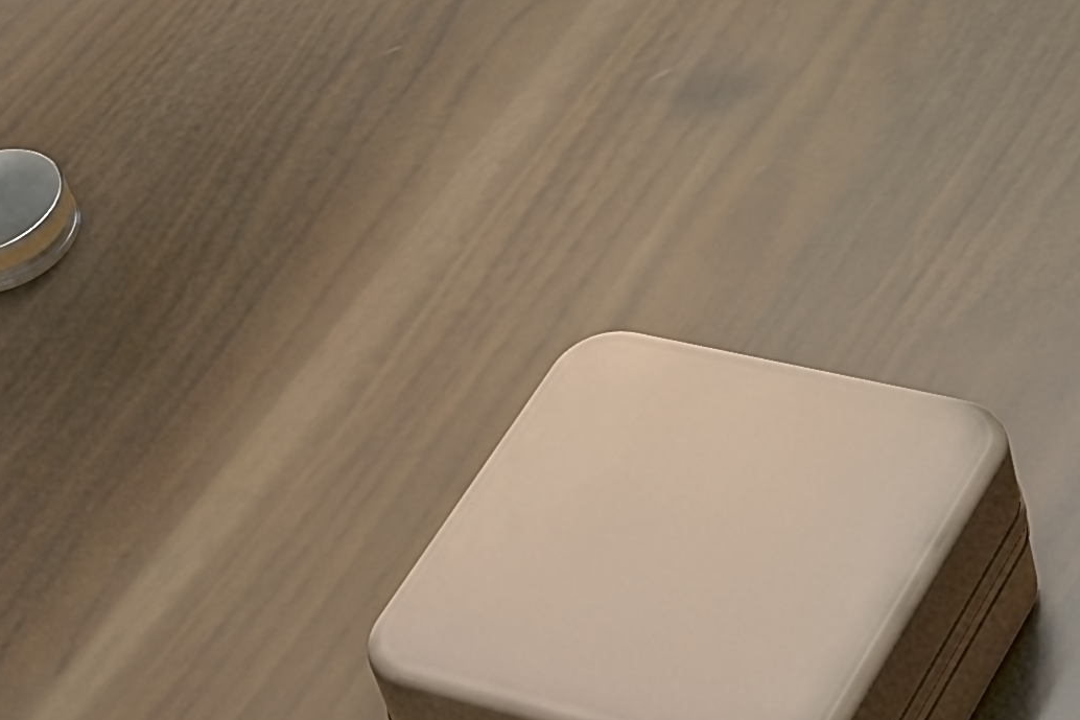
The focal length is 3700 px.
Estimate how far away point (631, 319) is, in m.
0.826
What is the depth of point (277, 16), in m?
0.941
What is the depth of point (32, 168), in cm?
90.1
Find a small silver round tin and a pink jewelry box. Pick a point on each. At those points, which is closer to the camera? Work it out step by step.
Small silver round tin: pixel (1, 244), depth ≈ 88.3 cm
Pink jewelry box: pixel (617, 618), depth ≈ 69.8 cm
Compare the depths: 69.8 < 88.3
Answer: pink jewelry box
